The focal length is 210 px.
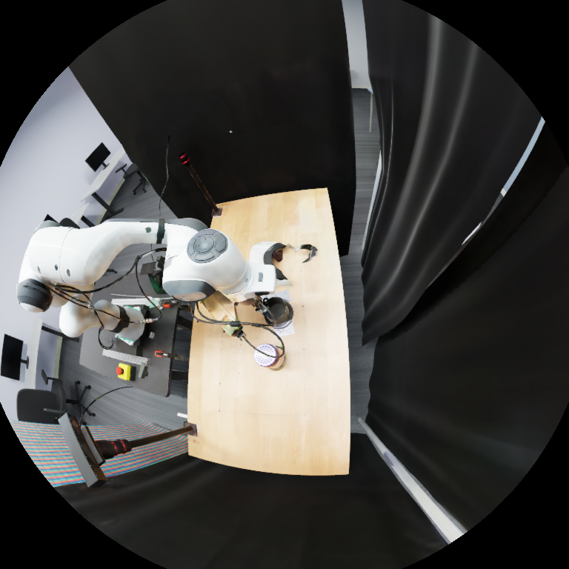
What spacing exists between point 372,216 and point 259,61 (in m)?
1.010

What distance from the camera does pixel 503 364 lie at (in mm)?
214

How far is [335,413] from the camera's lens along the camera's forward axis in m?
0.579

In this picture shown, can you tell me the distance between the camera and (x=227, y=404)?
0.648 m

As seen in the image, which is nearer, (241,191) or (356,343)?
(241,191)

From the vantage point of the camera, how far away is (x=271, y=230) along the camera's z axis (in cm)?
90.8

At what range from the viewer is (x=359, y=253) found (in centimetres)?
173.3

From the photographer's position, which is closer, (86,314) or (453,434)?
(453,434)

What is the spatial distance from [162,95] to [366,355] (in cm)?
186.2

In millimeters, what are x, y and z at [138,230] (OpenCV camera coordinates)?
(-297, -109, 350)

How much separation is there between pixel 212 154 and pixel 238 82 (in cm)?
36.0

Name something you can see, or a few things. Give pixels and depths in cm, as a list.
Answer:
- headset (262,252): 78.1 cm

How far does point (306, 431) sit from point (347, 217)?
3.974 ft

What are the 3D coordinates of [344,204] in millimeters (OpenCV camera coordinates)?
(358, -478, 1177)

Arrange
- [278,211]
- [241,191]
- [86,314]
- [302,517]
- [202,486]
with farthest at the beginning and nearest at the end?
[241,191], [278,211], [86,314], [202,486], [302,517]

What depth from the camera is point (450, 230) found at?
1.095 feet

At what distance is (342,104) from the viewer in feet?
2.034

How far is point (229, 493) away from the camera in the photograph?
0.389m
